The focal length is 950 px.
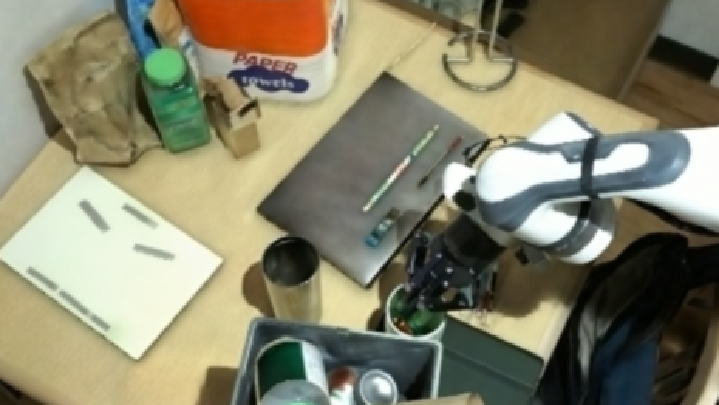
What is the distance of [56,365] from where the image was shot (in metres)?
1.45

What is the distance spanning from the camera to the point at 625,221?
239.5 cm

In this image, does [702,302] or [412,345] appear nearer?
[412,345]

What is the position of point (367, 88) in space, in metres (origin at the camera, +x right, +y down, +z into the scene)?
(0.014, -0.201, 1.679)

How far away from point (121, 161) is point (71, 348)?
308mm

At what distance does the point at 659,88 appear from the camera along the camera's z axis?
2.58 meters

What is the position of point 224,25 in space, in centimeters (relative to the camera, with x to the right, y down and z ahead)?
(-21.1, -27.8, 149.3)

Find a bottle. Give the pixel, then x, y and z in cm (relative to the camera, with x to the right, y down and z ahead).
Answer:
[288, 379], at (-7.6, 18.9, 102.7)

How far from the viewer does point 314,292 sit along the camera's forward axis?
1.35 m

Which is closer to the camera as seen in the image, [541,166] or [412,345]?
[541,166]

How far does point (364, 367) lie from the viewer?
1165 mm

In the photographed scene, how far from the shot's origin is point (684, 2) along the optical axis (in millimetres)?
2407

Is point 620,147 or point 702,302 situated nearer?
point 620,147

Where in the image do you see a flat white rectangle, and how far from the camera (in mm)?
(156, 277), 1501 mm

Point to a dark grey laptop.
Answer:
(379, 139)

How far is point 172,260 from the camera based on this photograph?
1.51 meters

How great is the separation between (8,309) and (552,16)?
1301mm

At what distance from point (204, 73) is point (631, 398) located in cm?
86.3

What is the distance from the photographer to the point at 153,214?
155.3 cm

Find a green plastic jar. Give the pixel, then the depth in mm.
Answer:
[186, 121], 1537 mm

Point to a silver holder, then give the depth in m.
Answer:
(446, 59), 1.696 m

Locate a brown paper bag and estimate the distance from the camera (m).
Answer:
[101, 115], 1.526 m

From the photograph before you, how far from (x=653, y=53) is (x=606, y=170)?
1811mm
